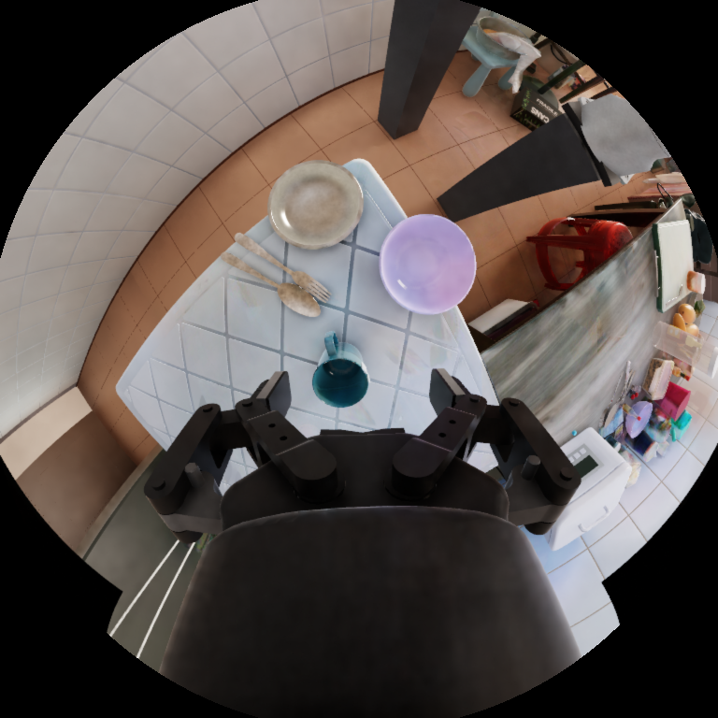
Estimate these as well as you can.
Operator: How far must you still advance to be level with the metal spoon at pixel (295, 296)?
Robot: 283 mm
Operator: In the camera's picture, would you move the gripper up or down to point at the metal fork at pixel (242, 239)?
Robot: up
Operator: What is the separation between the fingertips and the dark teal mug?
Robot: 313 mm
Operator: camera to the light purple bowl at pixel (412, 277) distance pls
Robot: 405 mm
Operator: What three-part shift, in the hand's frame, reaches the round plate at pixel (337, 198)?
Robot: left by 33 mm, up by 188 mm, forward by 279 mm
